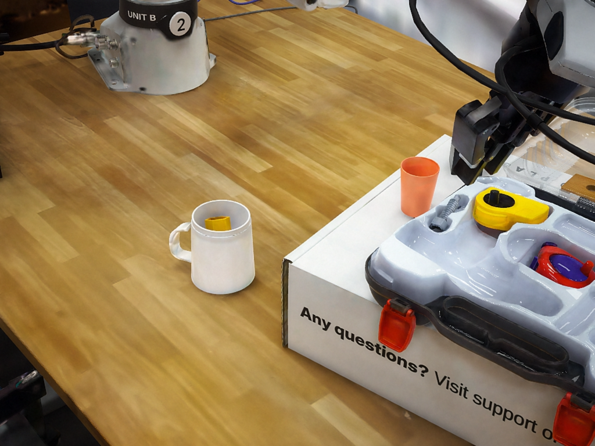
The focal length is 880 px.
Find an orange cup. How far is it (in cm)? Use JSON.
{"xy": [422, 190], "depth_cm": 88.8}
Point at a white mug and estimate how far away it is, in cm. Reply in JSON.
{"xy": [216, 255], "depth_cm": 95.0}
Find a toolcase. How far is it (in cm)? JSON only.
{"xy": [536, 356], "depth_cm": 67.8}
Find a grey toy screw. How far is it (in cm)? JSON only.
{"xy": [450, 208], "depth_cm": 82.6}
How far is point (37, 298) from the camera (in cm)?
97.0
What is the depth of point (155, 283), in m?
0.995
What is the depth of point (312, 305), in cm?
85.3
